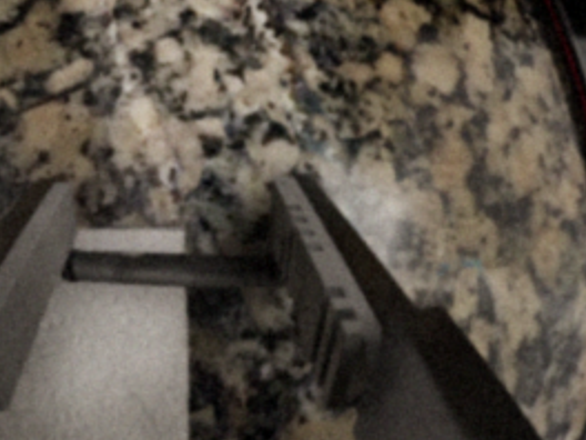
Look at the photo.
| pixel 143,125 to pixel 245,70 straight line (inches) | 1 |
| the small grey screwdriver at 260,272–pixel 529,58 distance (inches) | 4 |
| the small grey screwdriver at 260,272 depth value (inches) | 3 |
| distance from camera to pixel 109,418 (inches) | 3 |
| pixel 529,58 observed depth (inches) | 4 |
